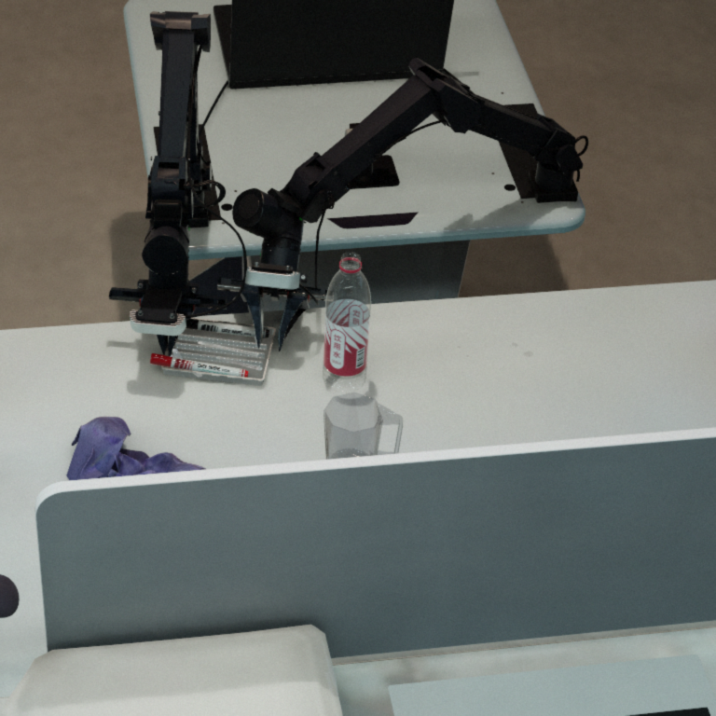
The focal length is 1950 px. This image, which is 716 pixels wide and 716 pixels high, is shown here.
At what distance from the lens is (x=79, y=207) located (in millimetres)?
4380

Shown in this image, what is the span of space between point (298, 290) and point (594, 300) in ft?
1.555

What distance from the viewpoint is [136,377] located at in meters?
2.824

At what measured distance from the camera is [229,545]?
2254 millimetres

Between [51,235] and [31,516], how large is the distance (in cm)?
178.0

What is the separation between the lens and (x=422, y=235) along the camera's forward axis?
312.3cm

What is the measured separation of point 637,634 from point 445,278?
103.4cm

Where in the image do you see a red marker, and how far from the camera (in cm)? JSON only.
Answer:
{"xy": [199, 365], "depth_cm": 281.3}

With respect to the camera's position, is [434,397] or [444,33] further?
[444,33]

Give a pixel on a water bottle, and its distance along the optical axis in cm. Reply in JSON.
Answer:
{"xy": [351, 353], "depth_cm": 276.3}

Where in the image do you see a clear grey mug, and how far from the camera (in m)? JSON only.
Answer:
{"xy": [346, 429], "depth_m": 2.699}

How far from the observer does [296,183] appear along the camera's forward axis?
2860mm

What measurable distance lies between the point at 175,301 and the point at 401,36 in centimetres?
83.5

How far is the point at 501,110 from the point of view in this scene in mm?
2985

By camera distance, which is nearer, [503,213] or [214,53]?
[503,213]

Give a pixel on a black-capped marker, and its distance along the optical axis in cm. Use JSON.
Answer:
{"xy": [248, 331], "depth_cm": 288.9}

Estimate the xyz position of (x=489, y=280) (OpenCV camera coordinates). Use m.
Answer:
(0.287, -0.170, 4.247)

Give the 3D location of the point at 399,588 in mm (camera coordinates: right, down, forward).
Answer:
(50, 278, 2349)

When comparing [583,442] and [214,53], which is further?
[214,53]

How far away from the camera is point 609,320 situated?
2.974 meters

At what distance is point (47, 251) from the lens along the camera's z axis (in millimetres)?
4252
